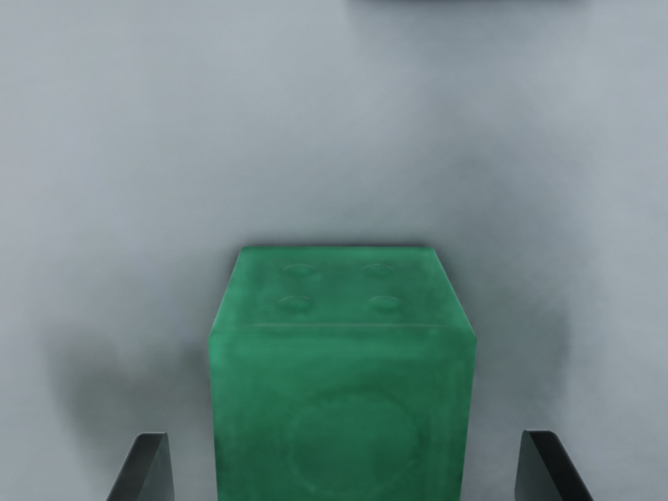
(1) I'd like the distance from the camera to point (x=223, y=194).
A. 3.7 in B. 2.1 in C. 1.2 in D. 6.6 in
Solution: D
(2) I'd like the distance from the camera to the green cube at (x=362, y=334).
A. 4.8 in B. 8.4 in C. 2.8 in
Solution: A
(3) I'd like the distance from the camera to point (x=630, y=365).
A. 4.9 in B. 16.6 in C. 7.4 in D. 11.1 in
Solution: C
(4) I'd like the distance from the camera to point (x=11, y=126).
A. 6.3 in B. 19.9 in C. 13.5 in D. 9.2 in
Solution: A
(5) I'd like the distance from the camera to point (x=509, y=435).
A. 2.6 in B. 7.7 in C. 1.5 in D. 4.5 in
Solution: B
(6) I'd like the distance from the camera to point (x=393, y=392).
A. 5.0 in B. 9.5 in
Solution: A
